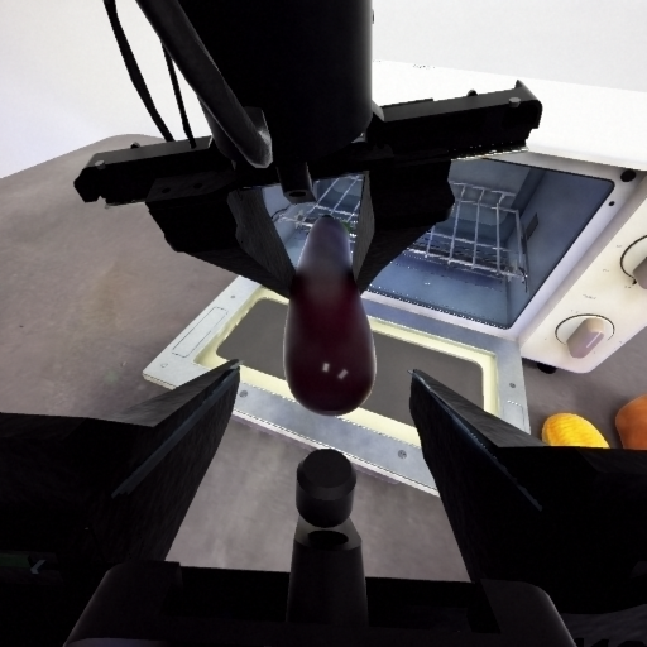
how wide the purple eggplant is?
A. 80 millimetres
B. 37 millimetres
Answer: B
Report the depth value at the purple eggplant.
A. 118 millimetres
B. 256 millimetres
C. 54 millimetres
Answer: A
